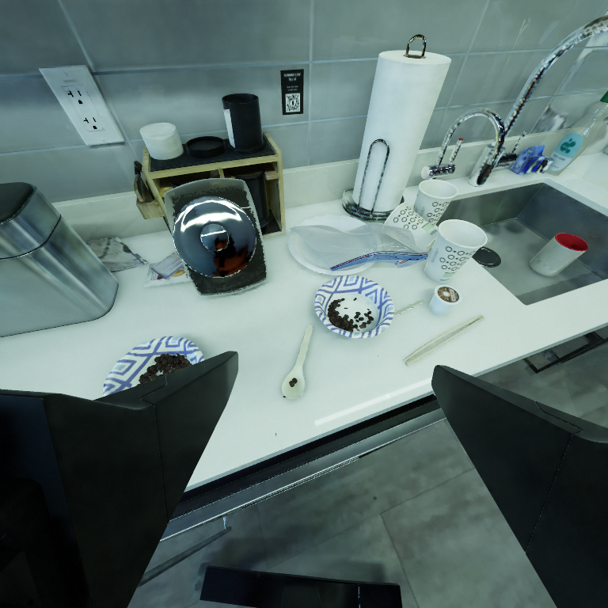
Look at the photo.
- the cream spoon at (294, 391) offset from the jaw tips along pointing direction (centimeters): 25
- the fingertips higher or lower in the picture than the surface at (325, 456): higher
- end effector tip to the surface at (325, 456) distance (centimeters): 36
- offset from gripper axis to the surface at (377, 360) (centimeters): right 11; down 15
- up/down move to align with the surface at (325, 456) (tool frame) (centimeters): down 28
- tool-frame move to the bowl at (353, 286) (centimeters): right 8; down 4; forward 41
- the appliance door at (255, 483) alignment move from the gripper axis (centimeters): left 9; down 31
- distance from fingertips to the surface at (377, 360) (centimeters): 36
